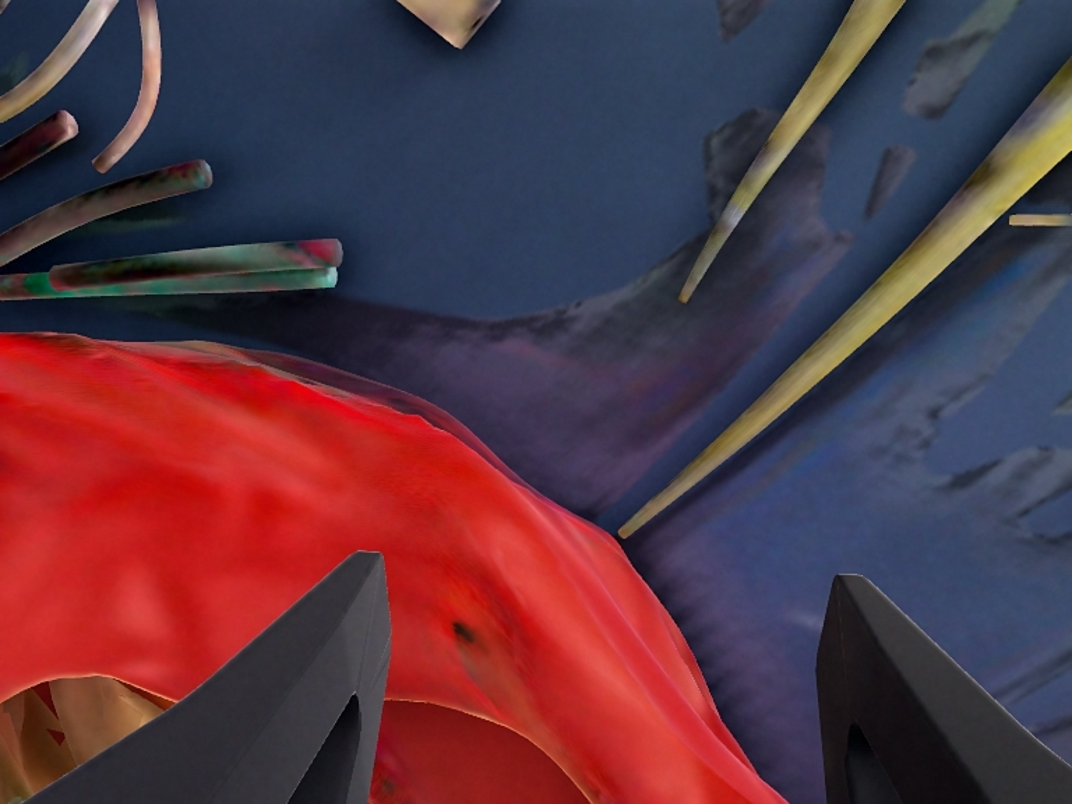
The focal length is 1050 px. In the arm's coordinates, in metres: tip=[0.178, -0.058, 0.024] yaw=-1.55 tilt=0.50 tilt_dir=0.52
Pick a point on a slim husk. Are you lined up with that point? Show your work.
Slim husk: pixel (997, 193)
Spot straight below the gripper: (743, 432)
Error right in the picture ≈ 0.044 m
Error up in the picture ≈ 0.050 m
Picture right, in the arm's axes = (cos(yaw), sin(yaw)) = (cos(-1.55), sin(-1.55)) = (0.021, -1.000)
Picture up, in the arm's axes = (-sin(yaw), cos(yaw)) = (1.000, 0.021)
Move = error right · picture right + error up · picture up = 0.044 · (0.021, -1.000) + 0.050 · (1.000, 0.021) = (0.051, -0.043) m
Goal = tip + move = (0.178, -0.058) + (0.051, -0.043) = (0.229, -0.101) m
Length of the move = √(0.051² + (-0.043)²) = 0.067 m
Lined up (within 0.02 m)? 0.067 ≥ 0.02, so no
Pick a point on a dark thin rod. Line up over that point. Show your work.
Dark thin rod: pixel (35, 141)
Spot straight below the gripper: (743, 432)
Error right in the picture ≈ -0.174 m
Error up in the picture ≈ 0.059 m
Picture right, in the arm's axes = (cos(yaw), sin(yaw)) = (cos(-1.55), sin(-1.55)) = (0.021, -1.000)
Picture up, in the arm's axes = (-sin(yaw), cos(yaw)) = (1.000, 0.021)
Move = error right · picture right + error up · picture up = -0.174 · (0.021, -1.000) + 0.059 · (1.000, 0.021) = (0.055, 0.175) m
Goal = tip + move = (0.178, -0.058) + (0.055, 0.175) = (0.233, 0.117) m
Length of the move = √(0.055² + 0.175²) = 0.183 m
Already lined up (within 0.02 m)? 0.183 ≥ 0.02, so no
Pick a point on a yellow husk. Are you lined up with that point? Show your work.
Yellow husk: pixel (860, 23)
Spot straight below the gripper: (743, 432)
Error right in the picture ≈ 0.017 m
Error up in the picture ≈ 0.082 m
Picture right, in the arm's axes = (cos(yaw), sin(yaw)) = (cos(-1.55), sin(-1.55)) = (0.021, -1.000)
Picture up, in the arm's axes = (-sin(yaw), cos(yaw)) = (1.000, 0.021)
Move = error right · picture right + error up · picture up = 0.017 · (0.021, -1.000) + 0.082 · (1.000, 0.021) = (0.082, -0.015) m
Goal = tip + move = (0.178, -0.058) + (0.082, -0.015) = (0.260, -0.073) m
Length of the move = √(0.082² + (-0.015)²) = 0.083 m
Lined up (within 0.02 m)? 0.083 ≥ 0.02, so no
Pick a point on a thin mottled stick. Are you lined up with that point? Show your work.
Thin mottled stick: pixel (219, 257)
Spot straight below the gripper: (743, 432)
Error right in the picture ≈ -0.123 m
Error up in the picture ≈ 0.033 m
Picture right, in the arm's axes = (cos(yaw), sin(yaw)) = (cos(-1.55), sin(-1.55)) = (0.021, -1.000)
Picture up, in the arm's axes = (-sin(yaw), cos(yaw)) = (1.000, 0.021)
Move = error right · picture right + error up · picture up = -0.123 · (0.021, -1.000) + 0.033 · (1.000, 0.021) = (0.030, 0.124) m
Goal = tip + move = (0.178, -0.058) + (0.030, 0.124) = (0.208, 0.066) m
Length of the move = √(0.030² + 0.124²) = 0.128 m
Lined up (within 0.02 m)? 0.128 ≥ 0.02, so no
